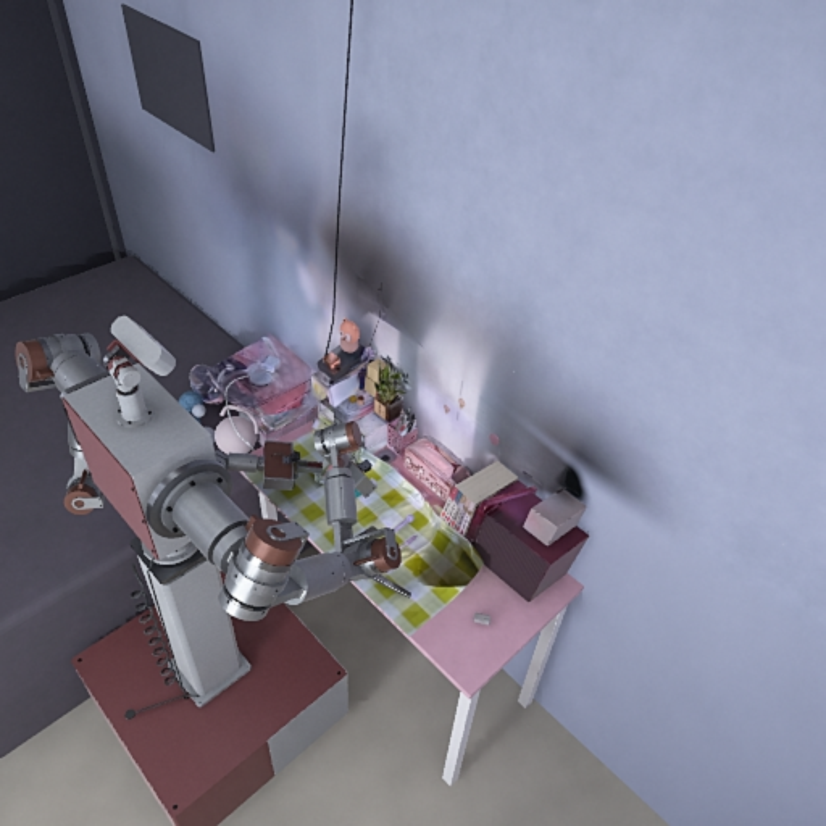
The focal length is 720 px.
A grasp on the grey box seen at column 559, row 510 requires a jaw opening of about 0.1 m.
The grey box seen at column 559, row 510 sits 1.7 m from the camera.
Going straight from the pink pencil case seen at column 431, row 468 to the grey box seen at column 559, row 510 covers 0.5 m.
